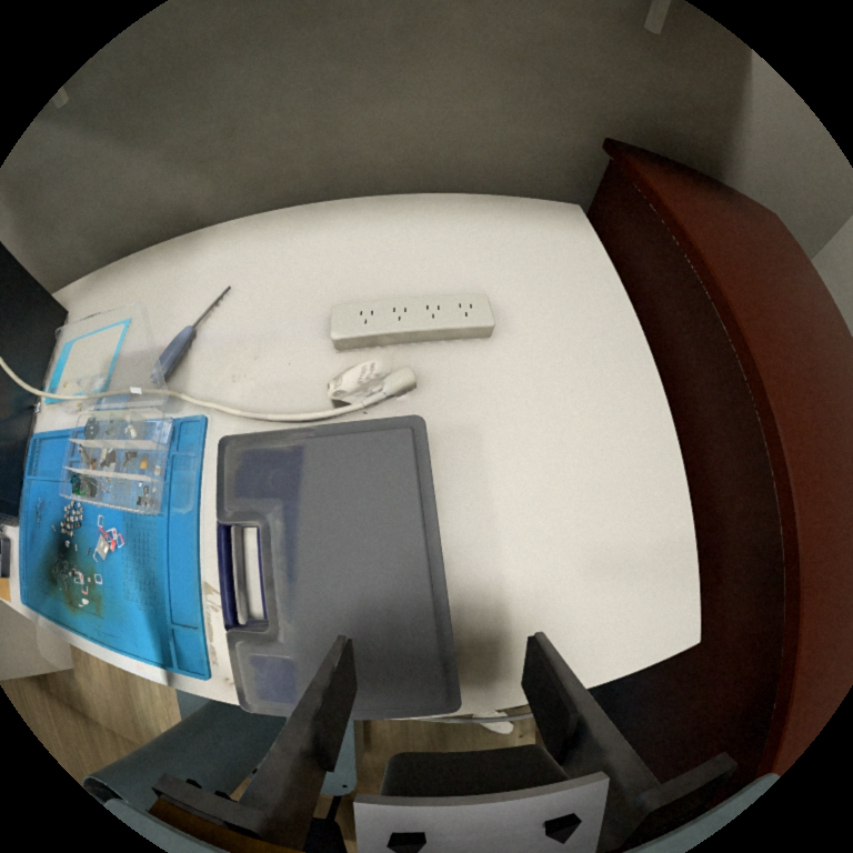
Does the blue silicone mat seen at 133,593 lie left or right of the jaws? Left.
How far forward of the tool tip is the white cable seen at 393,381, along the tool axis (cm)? Roughly 21.0 cm.
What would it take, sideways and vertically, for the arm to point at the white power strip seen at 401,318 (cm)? Left: 3.3 cm, then up: 22.6 cm.
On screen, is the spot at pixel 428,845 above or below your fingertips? Below.
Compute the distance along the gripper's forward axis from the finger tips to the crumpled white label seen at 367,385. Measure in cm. Roughly 22.7 cm.
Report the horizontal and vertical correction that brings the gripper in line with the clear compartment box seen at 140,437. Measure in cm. Left: 34.1 cm, then up: 9.6 cm.
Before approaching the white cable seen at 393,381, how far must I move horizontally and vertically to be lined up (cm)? Left: 3.8 cm, then up: 15.4 cm.
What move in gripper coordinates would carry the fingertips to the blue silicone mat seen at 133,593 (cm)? Left: 34.8 cm, then down: 8.8 cm, then forward: 14.9 cm.
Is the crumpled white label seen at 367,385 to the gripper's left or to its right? Left.
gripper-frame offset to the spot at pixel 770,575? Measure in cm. Right: 34.3 cm, then down: 4.8 cm, then forward: 8.2 cm.
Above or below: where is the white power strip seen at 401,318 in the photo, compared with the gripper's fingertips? Above.
